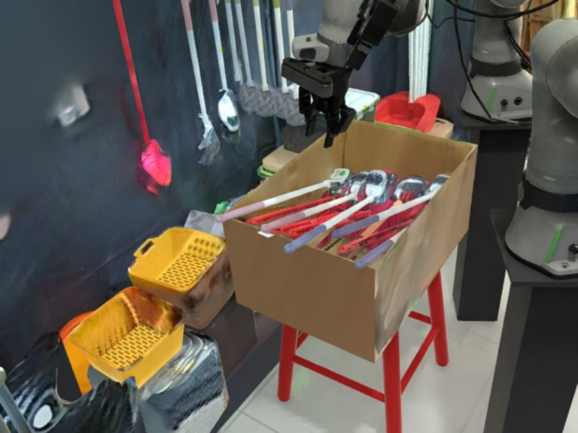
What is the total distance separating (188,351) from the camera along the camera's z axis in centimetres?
145.4

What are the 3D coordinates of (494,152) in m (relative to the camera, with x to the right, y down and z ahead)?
(0.567, -0.177, 1.588)

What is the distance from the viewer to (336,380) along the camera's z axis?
5.183 ft

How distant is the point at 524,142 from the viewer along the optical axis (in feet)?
5.12

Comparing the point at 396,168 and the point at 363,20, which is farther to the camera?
the point at 396,168

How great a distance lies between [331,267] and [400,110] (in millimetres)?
1728

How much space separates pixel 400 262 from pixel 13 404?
30.17 inches

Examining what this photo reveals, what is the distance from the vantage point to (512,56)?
4.734 ft

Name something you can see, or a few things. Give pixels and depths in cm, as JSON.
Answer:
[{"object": "yellow basket", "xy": [187, 261], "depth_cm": 161.0}, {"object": "blue-grey handled brush", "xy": [356, 225], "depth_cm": 122.6}, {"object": "red stool", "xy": [392, 394], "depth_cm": 147.0}, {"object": "hanging oval brush", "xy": [229, 117], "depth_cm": 177.8}]

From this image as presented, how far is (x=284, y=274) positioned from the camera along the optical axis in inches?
50.71

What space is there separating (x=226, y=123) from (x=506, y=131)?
816 mm

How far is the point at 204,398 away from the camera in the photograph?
4.741ft

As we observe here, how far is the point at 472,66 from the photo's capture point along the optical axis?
4.903 feet

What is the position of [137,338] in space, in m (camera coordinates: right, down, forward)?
(-0.395, 0.319, 1.502)

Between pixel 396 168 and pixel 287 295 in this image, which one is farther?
pixel 396 168

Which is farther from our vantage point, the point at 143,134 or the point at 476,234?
the point at 476,234

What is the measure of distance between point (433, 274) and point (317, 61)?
0.66 meters

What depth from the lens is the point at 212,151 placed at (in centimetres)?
174.9
